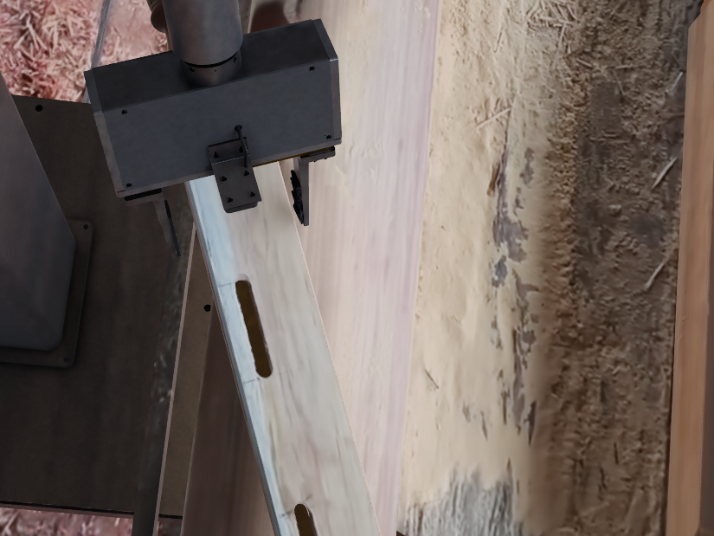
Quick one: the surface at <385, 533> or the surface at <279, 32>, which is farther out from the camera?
surface at <385, 533>
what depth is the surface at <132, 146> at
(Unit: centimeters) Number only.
75.5
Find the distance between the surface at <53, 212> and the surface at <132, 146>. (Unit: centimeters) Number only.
51.1
